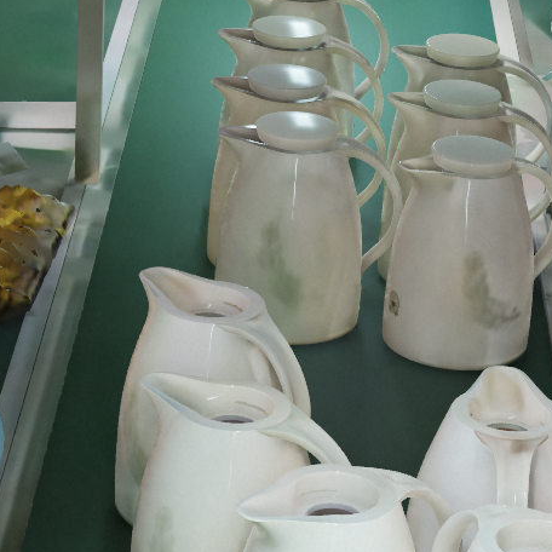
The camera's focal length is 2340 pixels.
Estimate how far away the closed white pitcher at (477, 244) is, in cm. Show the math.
True span: about 19.8 cm
Edge pixels: (465, 370), (484, 175)
Span in pixels = sqrt((484 - 465)^2 + (370 - 175)^2) = 196 px
Distance = focal length * true span / span in pixels = 2340 * 19.8 / 196 = 236.4 cm
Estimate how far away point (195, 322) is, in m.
1.927
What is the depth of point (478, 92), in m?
2.472
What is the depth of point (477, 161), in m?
2.286
